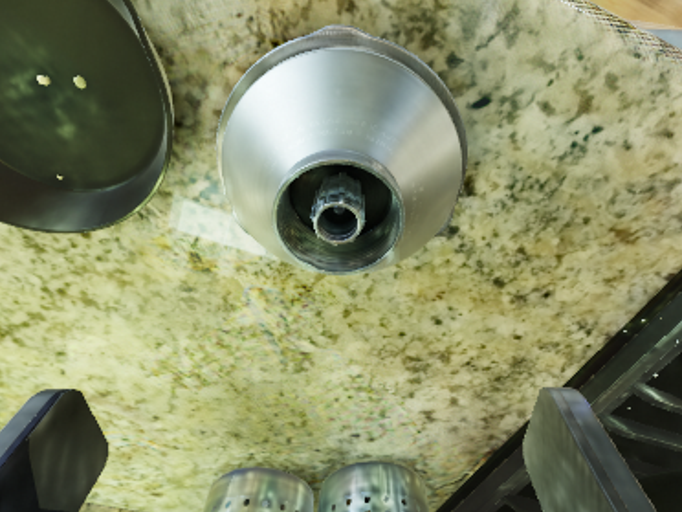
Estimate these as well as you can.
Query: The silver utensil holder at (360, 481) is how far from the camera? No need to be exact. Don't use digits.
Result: Forty centimetres
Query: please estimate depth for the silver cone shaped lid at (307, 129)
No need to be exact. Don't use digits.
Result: Fifteen centimetres
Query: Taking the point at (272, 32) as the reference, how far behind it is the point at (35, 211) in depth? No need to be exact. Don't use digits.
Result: Four centimetres
